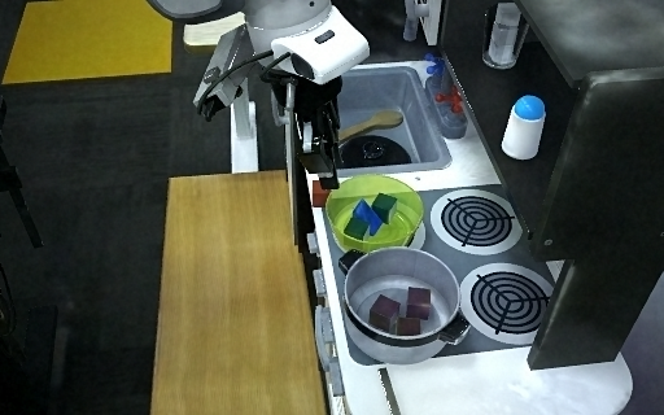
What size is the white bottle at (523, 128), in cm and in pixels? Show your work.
Physical size: about 6.2 cm
Endpoints: (517, 159), (531, 95)
Apparent size = sqrt((531 - 517)^2 + (159 - 95)^2) = 66 px
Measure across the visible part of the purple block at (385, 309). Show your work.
Physical size: about 3.4 cm
Endpoints: (377, 326), (390, 299)
Apparent size = sqrt((390 - 377)^2 + (326 - 299)^2) = 30 px
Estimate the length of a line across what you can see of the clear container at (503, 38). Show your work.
Physical size: about 4.5 cm
Endpoints: (483, 31), (522, 46)
Apparent size = sqrt((522 - 483)^2 + (46 - 31)^2) = 42 px
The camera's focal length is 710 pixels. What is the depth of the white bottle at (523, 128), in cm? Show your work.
Depth = focal length * physical size / apparent size = 710 * 6.2 / 66 = 66.7 cm
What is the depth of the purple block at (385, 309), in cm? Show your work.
Depth = focal length * physical size / apparent size = 710 * 3.4 / 30 = 80.5 cm
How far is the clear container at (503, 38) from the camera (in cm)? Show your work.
Depth = focal length * physical size / apparent size = 710 * 4.5 / 42 = 76.1 cm
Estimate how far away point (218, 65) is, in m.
0.74
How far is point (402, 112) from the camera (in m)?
1.18
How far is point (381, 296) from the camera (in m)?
0.79
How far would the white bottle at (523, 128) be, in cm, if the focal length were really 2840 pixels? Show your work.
Depth = focal length * physical size / apparent size = 2840 * 6.2 / 66 = 266.8 cm
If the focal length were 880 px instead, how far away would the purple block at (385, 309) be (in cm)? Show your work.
Depth = focal length * physical size / apparent size = 880 * 3.4 / 30 = 99.7 cm
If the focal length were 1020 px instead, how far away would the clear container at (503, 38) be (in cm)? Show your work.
Depth = focal length * physical size / apparent size = 1020 * 4.5 / 42 = 109.3 cm
